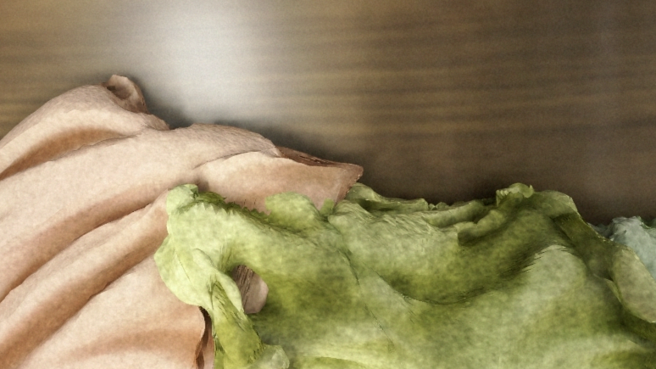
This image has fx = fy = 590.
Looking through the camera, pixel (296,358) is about 8.4 in away.
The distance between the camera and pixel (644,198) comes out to 9.1 in.
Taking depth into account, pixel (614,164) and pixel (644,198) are 0.8 in apart.
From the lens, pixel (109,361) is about 8.1 in away.
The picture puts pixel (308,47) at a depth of 9.2 in.
